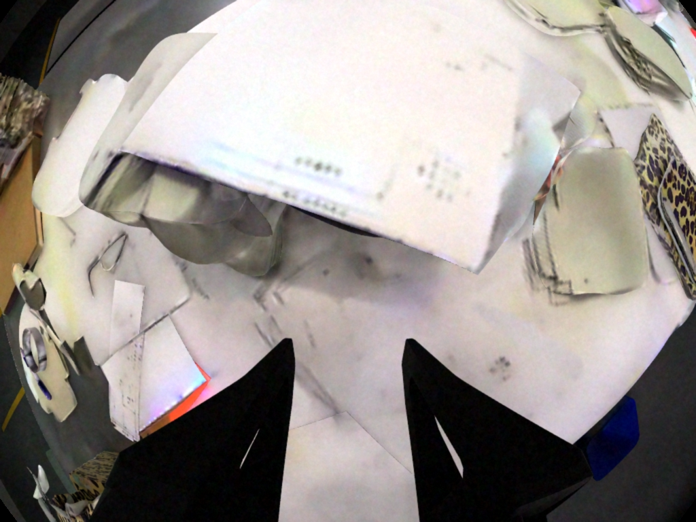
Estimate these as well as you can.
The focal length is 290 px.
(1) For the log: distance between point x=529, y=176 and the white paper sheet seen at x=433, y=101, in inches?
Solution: approximately 2.6 inches
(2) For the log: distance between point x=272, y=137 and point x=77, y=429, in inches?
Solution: approximately 22.7 inches
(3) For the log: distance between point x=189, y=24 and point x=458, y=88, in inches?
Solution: approximately 17.5 inches
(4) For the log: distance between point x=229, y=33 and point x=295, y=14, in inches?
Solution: approximately 1.8 inches
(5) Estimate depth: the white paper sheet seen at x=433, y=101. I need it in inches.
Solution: approximately 5.4 inches
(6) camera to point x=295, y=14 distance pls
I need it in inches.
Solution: approximately 5.6 inches
